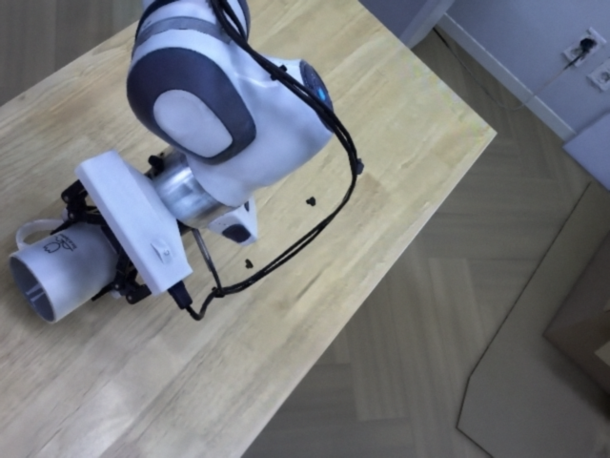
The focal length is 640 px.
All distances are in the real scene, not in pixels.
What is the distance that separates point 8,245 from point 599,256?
5.774 ft

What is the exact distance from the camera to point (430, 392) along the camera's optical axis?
164.8cm

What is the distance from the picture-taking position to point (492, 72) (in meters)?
2.190

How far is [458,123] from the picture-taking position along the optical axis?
1.078 m

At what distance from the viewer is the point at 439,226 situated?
1.866 meters

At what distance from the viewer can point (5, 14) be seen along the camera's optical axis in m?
1.628

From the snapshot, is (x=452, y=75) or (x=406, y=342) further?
(x=452, y=75)

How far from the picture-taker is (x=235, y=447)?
74.8 cm

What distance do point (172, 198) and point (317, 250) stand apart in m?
0.330

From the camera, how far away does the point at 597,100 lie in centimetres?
204.1

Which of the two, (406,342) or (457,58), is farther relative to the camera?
(457,58)

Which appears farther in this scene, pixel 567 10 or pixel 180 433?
pixel 567 10

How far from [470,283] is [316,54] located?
101.9cm

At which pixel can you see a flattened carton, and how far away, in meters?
(528, 392), 1.741 meters

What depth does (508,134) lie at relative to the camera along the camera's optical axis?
2.116 meters

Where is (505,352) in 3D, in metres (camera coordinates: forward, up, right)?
(1.765, -0.341, 0.554)

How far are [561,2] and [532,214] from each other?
639 millimetres

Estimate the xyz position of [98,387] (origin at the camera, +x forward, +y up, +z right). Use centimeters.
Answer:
(71.9, -17.8, -23.2)
